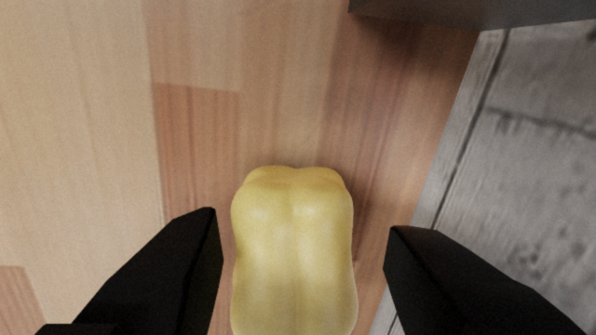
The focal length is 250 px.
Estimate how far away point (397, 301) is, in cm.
6.9
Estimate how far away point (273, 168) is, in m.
0.089
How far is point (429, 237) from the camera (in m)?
0.067
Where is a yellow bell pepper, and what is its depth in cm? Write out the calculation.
Position in the image: (304, 276)
Edges: (236, 250), (351, 250)
Size in pixels = 351 - 236 = 115 px
Actual size ≈ 3.4 cm
Depth = focal length × actual size / size in pixels = 250 × 3.4 / 115 = 7.4 cm
